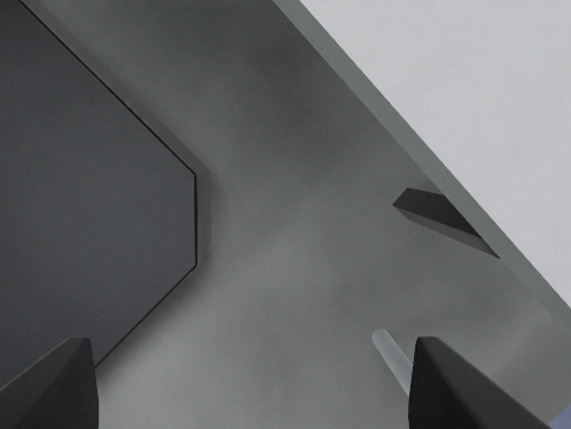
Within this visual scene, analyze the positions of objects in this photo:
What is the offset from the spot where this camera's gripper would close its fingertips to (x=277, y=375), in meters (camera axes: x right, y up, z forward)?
(-0.005, -0.183, 0.918)

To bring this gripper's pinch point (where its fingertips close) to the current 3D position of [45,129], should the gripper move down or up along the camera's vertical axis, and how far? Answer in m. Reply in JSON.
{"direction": "up", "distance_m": 0.102}

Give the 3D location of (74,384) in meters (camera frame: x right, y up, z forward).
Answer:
(-0.026, -0.021, 0.098)

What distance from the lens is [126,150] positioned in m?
0.763

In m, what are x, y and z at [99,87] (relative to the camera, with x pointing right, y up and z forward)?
(-0.175, 0.119, 0.758)

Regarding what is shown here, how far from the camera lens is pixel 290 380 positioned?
1.031 metres

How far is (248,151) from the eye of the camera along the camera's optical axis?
101.0 centimetres

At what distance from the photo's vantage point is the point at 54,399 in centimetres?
8.9

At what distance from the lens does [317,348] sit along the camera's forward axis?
1.029m

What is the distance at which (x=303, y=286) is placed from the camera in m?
1.023

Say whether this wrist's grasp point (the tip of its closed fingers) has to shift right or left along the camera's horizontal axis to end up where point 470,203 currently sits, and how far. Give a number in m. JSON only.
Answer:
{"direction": "right", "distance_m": 0.070}

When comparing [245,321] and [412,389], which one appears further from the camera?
[245,321]

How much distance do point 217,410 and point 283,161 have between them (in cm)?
32.7

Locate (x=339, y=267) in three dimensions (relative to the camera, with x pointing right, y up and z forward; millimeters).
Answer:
(68, -67, 1023)

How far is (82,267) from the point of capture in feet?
2.524

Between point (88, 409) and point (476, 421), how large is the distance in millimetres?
52

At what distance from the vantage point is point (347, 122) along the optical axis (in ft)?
3.314

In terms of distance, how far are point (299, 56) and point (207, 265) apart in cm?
28.3

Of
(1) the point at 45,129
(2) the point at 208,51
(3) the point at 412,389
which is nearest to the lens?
(3) the point at 412,389

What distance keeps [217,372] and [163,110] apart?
33.6cm

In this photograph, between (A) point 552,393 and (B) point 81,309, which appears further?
(A) point 552,393

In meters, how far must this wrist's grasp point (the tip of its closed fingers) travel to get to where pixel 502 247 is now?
0.209

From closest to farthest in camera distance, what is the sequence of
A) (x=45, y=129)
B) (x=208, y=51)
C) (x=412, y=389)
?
(x=412, y=389) < (x=45, y=129) < (x=208, y=51)

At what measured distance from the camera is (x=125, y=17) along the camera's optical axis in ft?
3.262

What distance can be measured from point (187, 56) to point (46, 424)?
37.13 inches

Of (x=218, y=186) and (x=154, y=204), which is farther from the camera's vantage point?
(x=218, y=186)

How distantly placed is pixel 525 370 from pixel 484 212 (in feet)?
2.685
